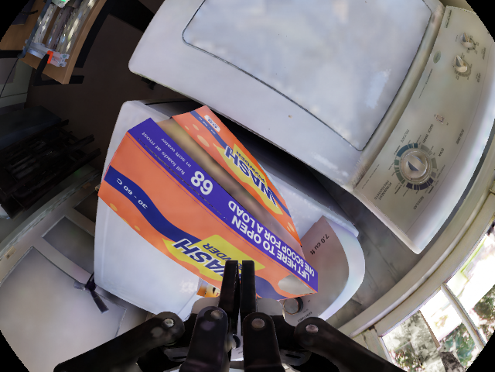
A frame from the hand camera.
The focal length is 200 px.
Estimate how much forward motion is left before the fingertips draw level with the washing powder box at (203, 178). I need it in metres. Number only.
0.049
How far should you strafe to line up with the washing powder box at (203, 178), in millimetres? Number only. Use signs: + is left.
28
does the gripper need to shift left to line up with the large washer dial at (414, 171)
no
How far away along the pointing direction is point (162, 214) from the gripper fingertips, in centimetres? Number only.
4.2
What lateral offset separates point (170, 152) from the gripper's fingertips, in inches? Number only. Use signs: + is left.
1.9
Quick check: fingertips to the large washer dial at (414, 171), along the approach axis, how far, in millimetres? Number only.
189
